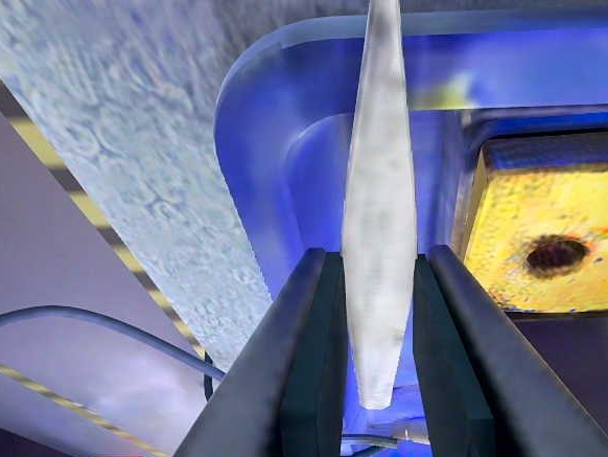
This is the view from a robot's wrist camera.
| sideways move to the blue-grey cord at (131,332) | 13.4cm to the left |
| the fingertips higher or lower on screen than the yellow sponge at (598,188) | lower |
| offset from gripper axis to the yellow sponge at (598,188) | 5.3cm to the right, 1.7cm up |
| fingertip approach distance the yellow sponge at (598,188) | 2.8cm |
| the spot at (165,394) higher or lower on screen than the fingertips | lower |
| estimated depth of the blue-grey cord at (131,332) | 22.7cm |
